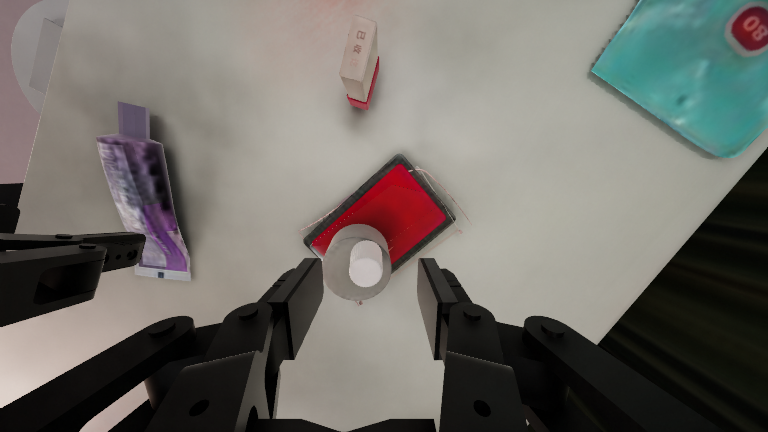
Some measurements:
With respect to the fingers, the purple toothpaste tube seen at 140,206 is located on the left.
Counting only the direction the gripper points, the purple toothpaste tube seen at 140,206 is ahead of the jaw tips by 0.092 m.
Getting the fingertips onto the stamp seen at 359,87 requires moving 0.009 m to the left, 0.100 m up and 0.068 m forward.
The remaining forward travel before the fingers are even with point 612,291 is 0.123 m.
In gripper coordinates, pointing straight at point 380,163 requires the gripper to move up.
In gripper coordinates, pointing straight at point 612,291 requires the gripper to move down.
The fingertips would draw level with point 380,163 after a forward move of 0.122 m.
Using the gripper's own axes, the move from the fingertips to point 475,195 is 0.095 m to the right, 0.021 m up and 0.123 m forward.
